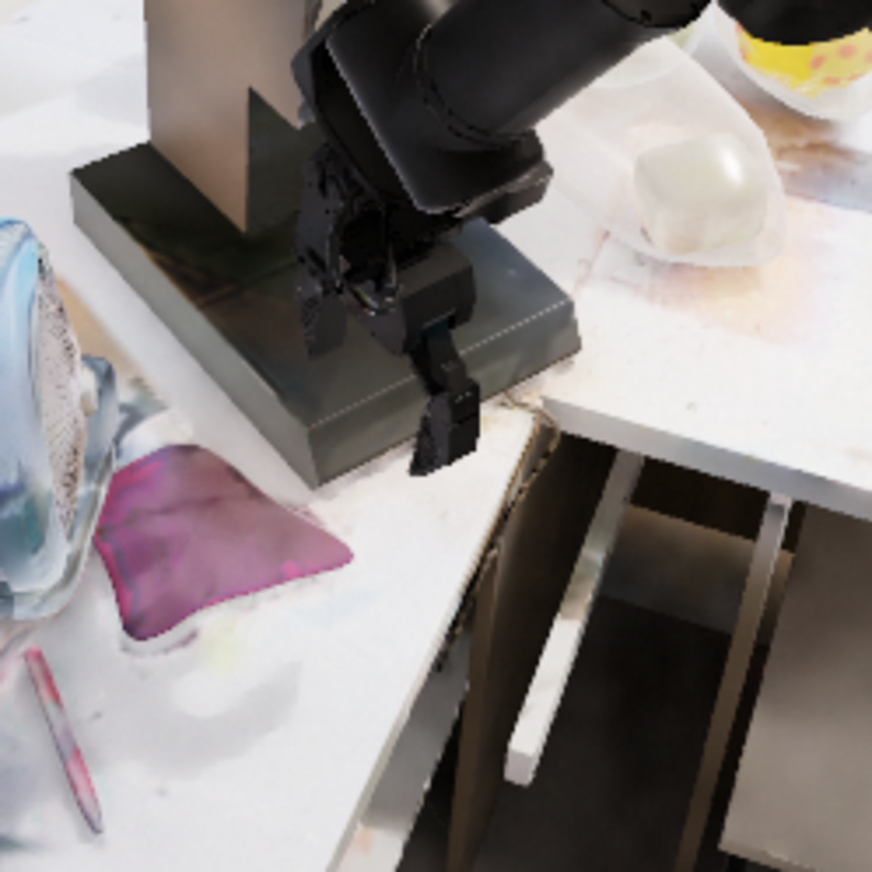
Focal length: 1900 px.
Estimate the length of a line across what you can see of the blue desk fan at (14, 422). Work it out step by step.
True size: about 26.8 cm
Opposite edges: (0, 217), (29, 615)
Size in pixels = sqrt((29 - 0)^2 + (615 - 217)^2) = 399 px
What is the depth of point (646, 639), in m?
2.208
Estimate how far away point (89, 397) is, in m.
1.257
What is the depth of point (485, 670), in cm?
167.7
